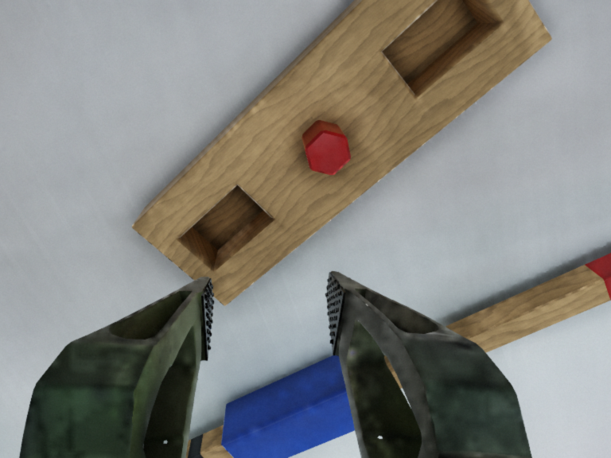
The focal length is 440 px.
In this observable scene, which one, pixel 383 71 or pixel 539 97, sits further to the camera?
pixel 539 97

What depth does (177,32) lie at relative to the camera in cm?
19.5

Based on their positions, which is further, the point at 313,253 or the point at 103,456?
the point at 313,253

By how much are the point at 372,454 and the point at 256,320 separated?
0.519 feet

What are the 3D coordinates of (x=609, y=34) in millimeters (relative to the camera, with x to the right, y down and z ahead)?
(137, -89, 212)

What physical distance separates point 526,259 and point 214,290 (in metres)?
0.177

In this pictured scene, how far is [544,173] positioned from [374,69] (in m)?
0.116

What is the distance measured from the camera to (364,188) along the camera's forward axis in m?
0.206

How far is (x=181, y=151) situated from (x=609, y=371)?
0.302 meters

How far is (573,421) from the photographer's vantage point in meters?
0.319

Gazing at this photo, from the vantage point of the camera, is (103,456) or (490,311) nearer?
(103,456)

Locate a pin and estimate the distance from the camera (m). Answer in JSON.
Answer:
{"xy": [326, 159], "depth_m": 0.176}

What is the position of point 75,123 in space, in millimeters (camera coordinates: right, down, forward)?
(-114, -52, 208)

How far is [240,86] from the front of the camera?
8.17 inches

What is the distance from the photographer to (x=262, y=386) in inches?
11.37

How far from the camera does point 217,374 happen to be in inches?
11.09

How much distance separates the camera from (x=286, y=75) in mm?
183

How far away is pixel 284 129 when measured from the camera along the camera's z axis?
0.191m
